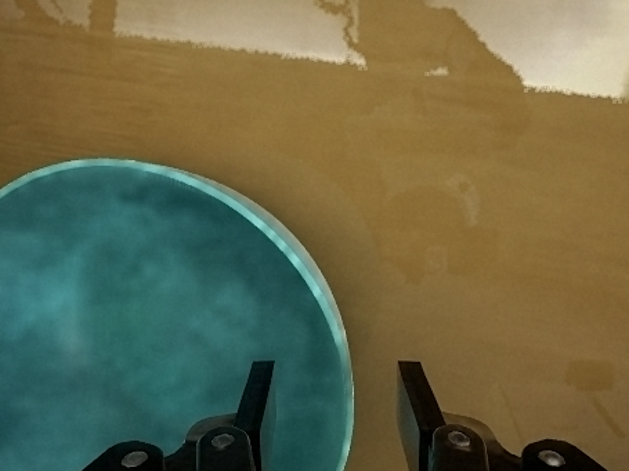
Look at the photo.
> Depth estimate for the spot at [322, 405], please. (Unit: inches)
Roughly 8.6 in.
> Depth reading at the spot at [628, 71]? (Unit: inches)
It's roughly 7.5 in from the lens.
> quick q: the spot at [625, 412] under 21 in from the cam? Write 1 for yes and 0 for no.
1
